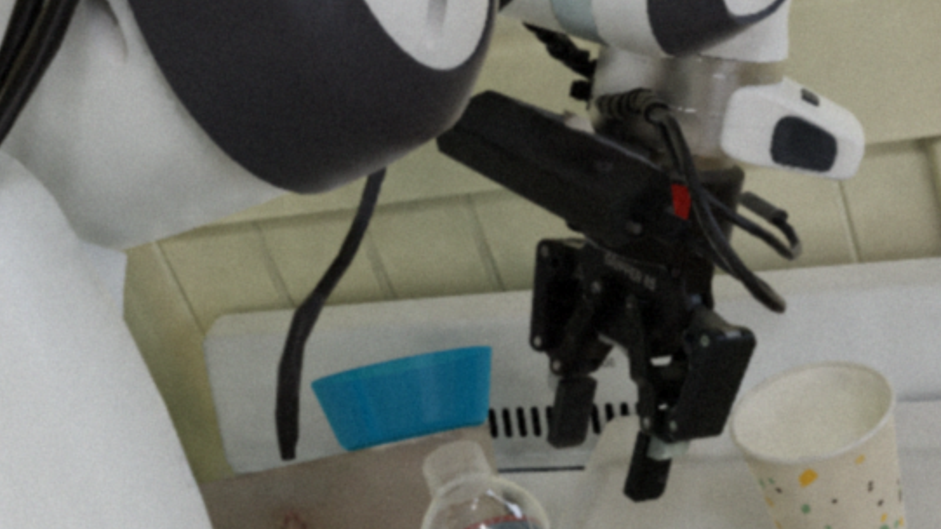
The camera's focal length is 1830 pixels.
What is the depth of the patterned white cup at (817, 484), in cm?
93.4
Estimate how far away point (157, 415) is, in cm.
35.9
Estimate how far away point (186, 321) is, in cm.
136.2
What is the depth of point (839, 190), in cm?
114.7
